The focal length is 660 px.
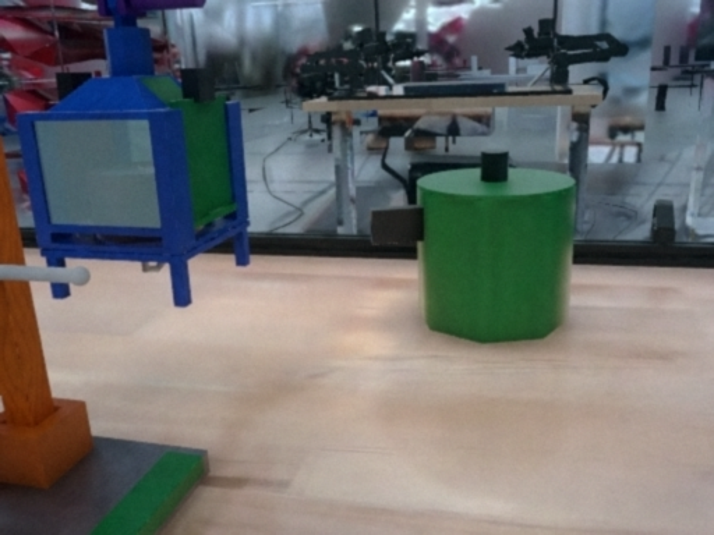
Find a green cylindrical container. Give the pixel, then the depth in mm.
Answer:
(519, 293), 423 mm

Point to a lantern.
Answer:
(77, 172)

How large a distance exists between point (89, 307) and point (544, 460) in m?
0.38

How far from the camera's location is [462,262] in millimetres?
425

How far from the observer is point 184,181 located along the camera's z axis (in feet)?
1.07

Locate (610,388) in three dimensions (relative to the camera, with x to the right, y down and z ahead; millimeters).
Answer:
(143, 68, 370)

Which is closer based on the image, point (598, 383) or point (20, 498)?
point (20, 498)

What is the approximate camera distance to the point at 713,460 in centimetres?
30.1

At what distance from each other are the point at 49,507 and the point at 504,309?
11.05 inches

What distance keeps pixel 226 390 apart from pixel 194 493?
96 millimetres

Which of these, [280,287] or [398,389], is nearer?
[398,389]

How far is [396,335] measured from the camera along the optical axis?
453mm

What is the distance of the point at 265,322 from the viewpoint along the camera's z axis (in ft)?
1.59

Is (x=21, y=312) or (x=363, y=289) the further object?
(x=363, y=289)

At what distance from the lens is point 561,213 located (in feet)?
1.39

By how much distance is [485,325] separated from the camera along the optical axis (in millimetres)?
428

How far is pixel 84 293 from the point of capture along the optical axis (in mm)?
565

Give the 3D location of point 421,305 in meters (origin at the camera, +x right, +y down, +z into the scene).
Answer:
(0.048, 0.028, 0.481)

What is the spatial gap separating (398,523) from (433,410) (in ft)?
0.30

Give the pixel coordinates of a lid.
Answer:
[497,177]
